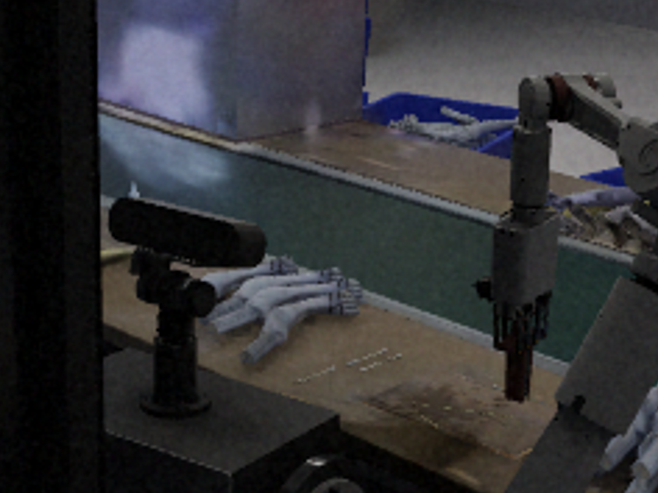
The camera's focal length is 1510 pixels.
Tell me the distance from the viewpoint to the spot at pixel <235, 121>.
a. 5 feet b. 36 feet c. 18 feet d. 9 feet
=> d
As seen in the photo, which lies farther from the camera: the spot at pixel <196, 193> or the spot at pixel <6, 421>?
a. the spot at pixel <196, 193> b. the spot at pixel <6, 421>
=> a
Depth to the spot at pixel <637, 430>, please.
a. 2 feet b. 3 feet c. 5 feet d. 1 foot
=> c
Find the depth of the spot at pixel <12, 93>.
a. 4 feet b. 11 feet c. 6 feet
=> a
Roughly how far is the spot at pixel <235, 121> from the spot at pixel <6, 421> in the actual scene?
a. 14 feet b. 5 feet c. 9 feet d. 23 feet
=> b
